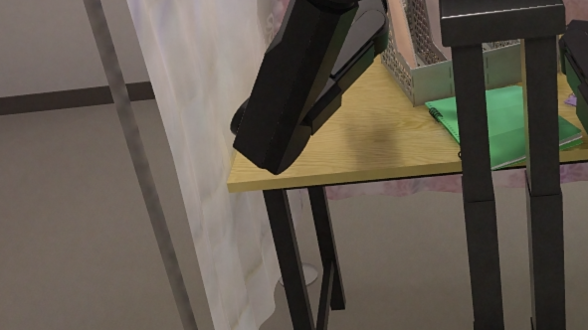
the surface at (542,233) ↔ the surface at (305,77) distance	0.42 m
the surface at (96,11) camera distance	1.35 m
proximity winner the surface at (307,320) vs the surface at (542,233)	the surface at (542,233)
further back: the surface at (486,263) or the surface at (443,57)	the surface at (443,57)
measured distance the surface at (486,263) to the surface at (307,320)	0.71 m
